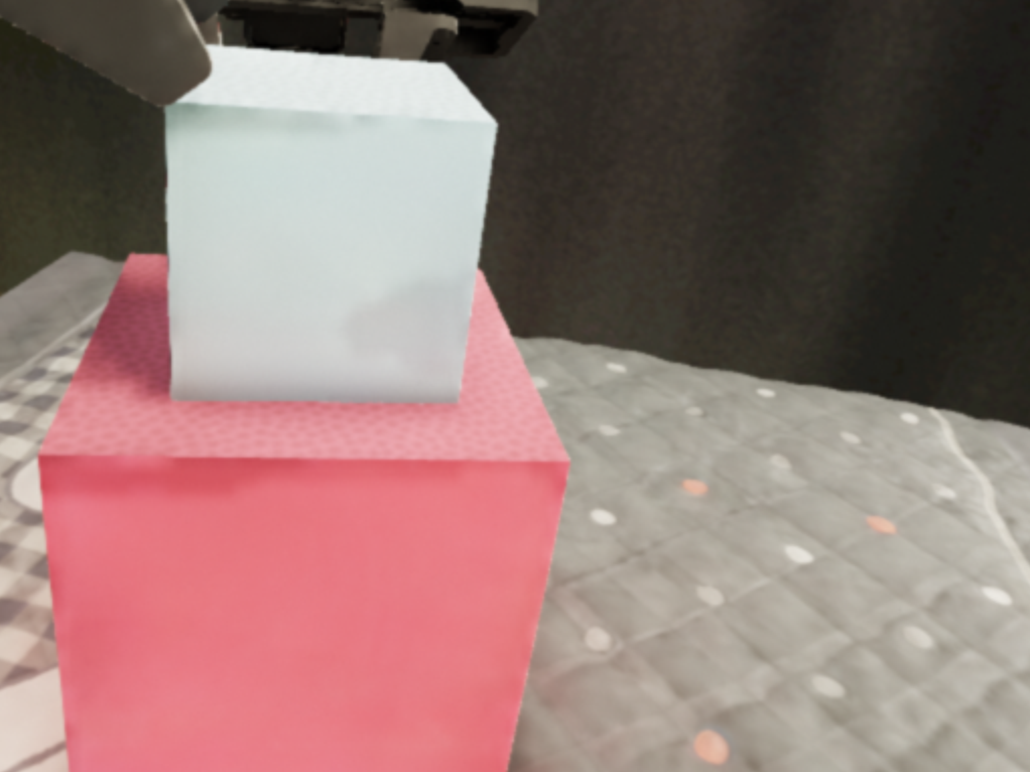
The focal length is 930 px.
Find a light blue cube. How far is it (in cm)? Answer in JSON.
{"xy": [365, 254], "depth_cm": 17.9}
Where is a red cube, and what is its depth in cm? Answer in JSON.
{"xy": [349, 573], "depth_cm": 18.7}
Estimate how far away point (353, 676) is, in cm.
20.0
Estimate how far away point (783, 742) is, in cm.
25.5
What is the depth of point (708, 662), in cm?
28.0
